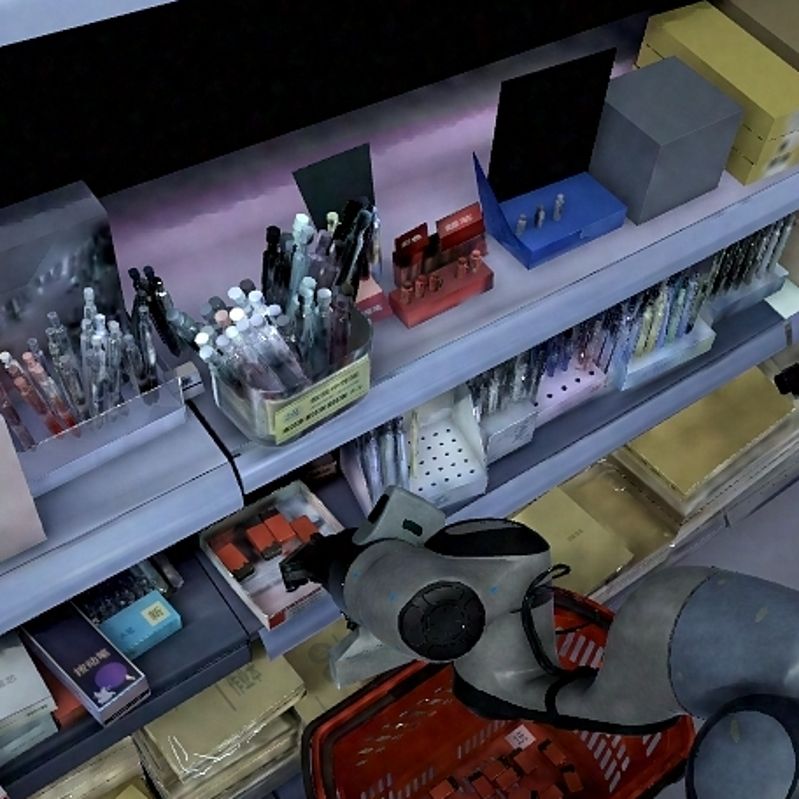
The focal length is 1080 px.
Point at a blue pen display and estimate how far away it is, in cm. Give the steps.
Pixel: (523, 179)
Edge pixels: (542, 70), (555, 257)
Size in pixels = √((555 - 542)² + (257 - 70)²) = 187 px
True size ≈ 18.0 cm
Depth = focal length × true size / size in pixels = 1080 × 18.0 / 187 = 104.0 cm
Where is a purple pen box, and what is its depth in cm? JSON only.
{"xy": [65, 629], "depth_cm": 104.5}
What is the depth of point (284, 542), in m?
1.209
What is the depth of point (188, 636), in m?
1.132
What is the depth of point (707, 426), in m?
1.793
